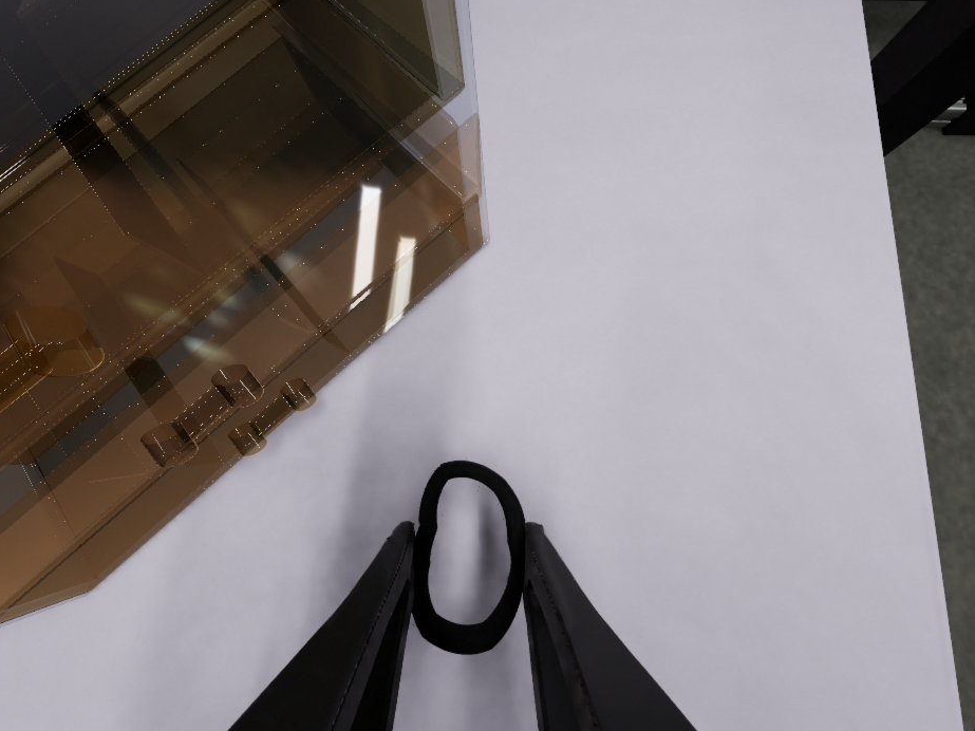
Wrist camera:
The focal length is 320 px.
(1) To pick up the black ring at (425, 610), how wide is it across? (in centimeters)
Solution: 3.2 cm
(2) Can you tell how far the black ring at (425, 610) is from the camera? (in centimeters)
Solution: 8.9 cm
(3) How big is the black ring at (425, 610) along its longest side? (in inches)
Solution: 2.1 in
